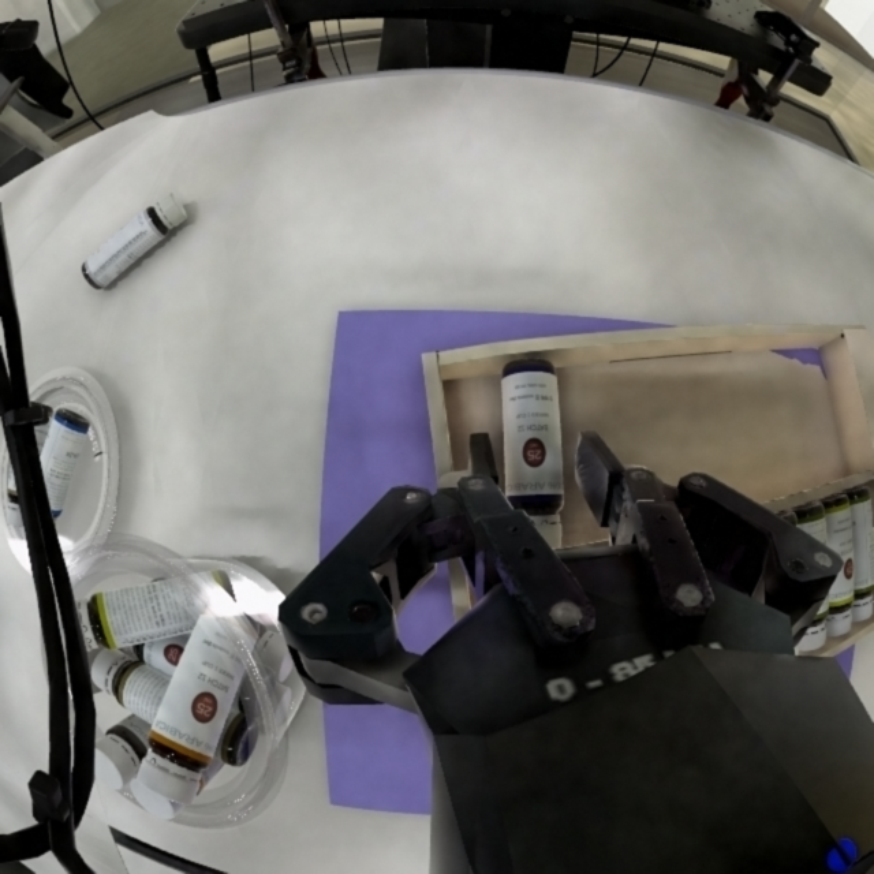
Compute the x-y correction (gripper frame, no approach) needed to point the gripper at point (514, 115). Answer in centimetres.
In the gripper frame, pointing the fingers straight at point (514, 115) calls for a shift of 1.3 cm to the right and 17.9 cm up.

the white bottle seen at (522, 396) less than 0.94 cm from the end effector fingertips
no

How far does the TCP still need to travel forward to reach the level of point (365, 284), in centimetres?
Close to 7.3 cm.

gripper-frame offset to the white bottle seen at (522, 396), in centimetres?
Move 0.3 cm to the left, 2.0 cm up and 1.2 cm forward.

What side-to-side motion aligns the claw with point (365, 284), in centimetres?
Something like 7.5 cm to the left.

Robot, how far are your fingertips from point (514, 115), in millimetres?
The fingertips are 234 mm from point (514, 115).

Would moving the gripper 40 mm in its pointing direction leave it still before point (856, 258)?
yes

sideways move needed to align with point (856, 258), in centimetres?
That's 30.2 cm to the right.

